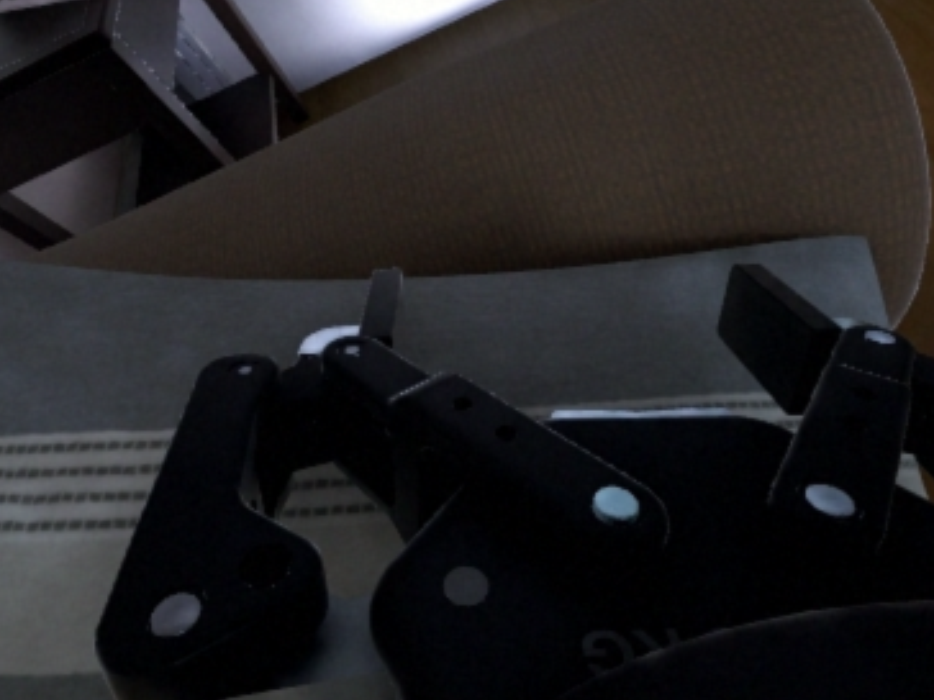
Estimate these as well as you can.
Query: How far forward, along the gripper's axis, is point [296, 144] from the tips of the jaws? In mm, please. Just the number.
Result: 161
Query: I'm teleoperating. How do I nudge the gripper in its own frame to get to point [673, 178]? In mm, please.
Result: 58 right, then 10 up, then 73 forward
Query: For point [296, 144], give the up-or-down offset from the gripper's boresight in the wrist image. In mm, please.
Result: 4 up
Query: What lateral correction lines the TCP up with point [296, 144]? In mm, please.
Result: 107 left
